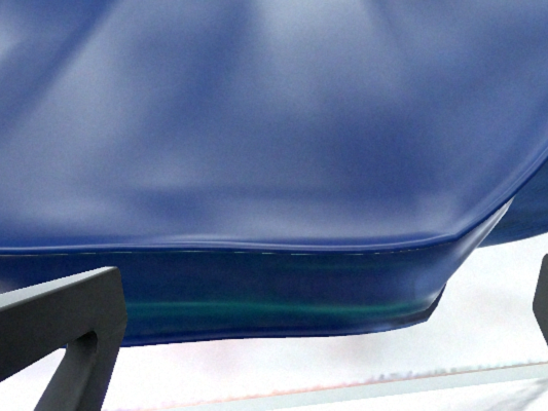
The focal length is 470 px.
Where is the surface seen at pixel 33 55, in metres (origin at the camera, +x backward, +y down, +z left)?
(-0.226, -0.070, 0.113)

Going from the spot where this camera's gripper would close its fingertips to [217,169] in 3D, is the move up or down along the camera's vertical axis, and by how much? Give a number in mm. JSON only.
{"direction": "up", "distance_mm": 33}

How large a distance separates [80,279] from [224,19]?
0.553 ft

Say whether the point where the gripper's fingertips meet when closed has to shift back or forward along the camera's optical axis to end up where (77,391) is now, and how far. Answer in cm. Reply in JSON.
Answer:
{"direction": "back", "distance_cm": 1.7}

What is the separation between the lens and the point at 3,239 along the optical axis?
0.194 m

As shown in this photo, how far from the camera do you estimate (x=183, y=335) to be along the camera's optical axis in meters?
0.259

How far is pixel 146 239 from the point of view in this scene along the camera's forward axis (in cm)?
19.0

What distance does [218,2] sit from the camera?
0.222m

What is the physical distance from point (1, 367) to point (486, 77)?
0.664ft

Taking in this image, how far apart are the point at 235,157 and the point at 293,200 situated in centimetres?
3.1

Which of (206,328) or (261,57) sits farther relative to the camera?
(206,328)

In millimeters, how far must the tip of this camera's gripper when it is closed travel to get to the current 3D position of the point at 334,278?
113

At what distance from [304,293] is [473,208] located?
83mm

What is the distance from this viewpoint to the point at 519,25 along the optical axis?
7.84 inches

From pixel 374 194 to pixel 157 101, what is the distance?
0.103 m

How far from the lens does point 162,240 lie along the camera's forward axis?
189 mm

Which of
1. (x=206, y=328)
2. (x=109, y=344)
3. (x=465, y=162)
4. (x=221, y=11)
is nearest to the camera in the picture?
(x=109, y=344)

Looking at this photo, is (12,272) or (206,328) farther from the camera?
(206,328)

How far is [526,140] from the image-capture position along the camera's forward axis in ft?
0.633

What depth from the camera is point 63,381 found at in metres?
0.085

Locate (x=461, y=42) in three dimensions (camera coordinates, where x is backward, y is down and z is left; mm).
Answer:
(-205, -72, -83)

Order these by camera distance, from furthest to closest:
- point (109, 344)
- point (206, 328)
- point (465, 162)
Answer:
point (206, 328) → point (465, 162) → point (109, 344)

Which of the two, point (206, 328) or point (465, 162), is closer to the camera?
point (465, 162)

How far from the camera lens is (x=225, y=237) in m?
0.191

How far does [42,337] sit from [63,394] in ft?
0.059

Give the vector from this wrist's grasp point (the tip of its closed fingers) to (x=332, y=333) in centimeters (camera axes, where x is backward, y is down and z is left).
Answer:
(-15.0, 5.1, -1.9)

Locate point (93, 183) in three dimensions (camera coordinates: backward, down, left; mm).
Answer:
(-200, -9, 75)
